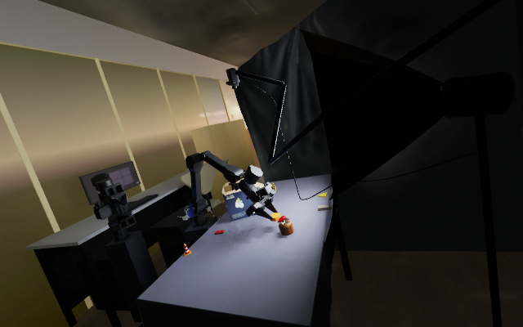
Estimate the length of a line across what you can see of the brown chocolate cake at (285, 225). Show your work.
True size ≈ 7.6 cm
Edges: (283, 216), (288, 235)
Size in pixels = √((288 - 283)² + (235 - 216)²) = 20 px
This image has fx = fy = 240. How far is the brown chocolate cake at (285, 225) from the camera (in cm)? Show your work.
Depth = focal length × true size / size in pixels = 240 × 7.6 / 20 = 91.2 cm
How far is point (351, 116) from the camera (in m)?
1.05
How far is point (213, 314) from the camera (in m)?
0.65
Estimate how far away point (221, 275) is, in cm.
79.7
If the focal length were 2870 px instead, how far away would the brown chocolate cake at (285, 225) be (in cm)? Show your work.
Depth = focal length × true size / size in pixels = 2870 × 7.6 / 20 = 1090.6 cm
